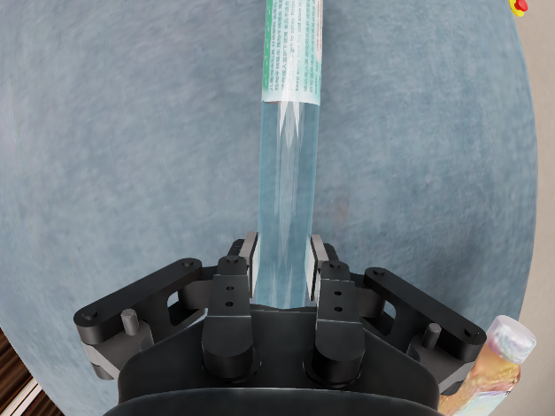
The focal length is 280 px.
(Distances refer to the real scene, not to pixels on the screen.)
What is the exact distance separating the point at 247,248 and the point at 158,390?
0.087 meters

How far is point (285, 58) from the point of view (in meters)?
0.112

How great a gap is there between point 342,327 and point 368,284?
1.84 inches

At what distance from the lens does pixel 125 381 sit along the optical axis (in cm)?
5.1

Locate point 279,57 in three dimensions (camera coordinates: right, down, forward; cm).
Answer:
(0.1, -6.7, 11.3)

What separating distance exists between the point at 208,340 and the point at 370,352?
0.043m

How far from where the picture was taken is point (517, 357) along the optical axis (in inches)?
4.61

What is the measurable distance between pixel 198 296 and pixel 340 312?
0.201ft

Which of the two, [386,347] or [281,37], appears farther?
[281,37]

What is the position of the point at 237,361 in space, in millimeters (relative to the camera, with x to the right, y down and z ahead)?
(-9, 34, 55)

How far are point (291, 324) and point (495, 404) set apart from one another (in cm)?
19.3

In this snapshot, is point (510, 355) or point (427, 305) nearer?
point (427, 305)

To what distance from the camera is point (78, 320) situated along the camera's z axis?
6.6 cm

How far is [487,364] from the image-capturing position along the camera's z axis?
0.127 metres

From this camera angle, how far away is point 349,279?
10.5cm

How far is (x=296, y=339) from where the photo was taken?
72mm

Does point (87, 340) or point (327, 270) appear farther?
point (327, 270)

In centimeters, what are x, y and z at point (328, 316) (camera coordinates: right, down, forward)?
(1.4, 3.0, 7.4)

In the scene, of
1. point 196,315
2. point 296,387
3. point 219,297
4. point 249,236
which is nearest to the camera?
point 296,387

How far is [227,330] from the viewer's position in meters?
0.063

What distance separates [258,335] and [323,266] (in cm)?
4.9

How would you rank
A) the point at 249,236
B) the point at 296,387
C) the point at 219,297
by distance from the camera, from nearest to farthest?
the point at 296,387, the point at 219,297, the point at 249,236

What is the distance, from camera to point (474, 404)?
0.404 ft
